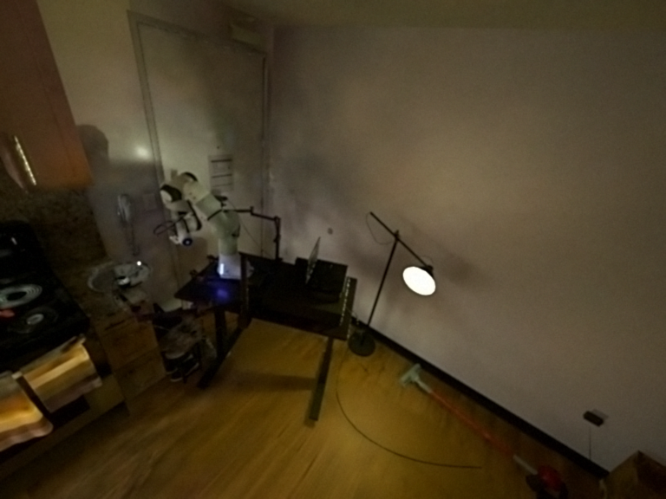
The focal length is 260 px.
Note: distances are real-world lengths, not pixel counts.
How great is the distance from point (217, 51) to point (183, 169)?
869mm

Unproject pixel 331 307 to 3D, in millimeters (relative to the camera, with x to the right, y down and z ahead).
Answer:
(-8, 335, 1502)

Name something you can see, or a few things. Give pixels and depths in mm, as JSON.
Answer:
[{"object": "towel", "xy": [75, 366], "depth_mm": 1208}, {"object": "drawer", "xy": [117, 349], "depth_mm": 1491}]

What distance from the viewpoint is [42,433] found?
1.146m

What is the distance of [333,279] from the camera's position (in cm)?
158.5

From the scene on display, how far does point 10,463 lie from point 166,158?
1.790 metres

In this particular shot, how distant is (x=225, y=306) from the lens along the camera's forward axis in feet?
4.378

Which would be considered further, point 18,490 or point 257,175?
point 257,175

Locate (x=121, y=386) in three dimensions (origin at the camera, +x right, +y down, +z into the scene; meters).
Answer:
(-1.313, 0.855, 1.609)

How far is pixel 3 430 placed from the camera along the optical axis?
105.9 cm

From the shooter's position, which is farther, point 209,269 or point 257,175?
point 257,175

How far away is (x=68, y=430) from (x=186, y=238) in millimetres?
1165

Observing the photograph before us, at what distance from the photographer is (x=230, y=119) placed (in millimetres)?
2117

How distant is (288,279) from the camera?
166.6cm

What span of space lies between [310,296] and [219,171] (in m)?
1.432

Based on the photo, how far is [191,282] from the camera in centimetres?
162.9

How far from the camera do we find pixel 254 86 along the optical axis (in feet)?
7.137
